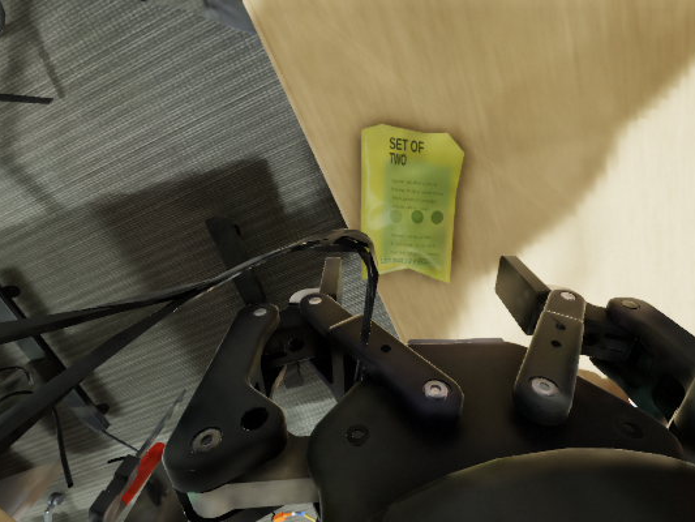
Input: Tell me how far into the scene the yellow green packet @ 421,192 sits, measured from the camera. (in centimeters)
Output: 19 centimeters
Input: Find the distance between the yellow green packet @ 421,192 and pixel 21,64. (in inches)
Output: 46 inches
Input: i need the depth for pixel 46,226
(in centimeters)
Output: 105 centimeters
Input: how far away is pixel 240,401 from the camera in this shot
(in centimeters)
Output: 8 centimeters
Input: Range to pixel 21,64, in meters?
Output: 0.87 meters
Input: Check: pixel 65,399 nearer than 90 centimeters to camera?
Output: No
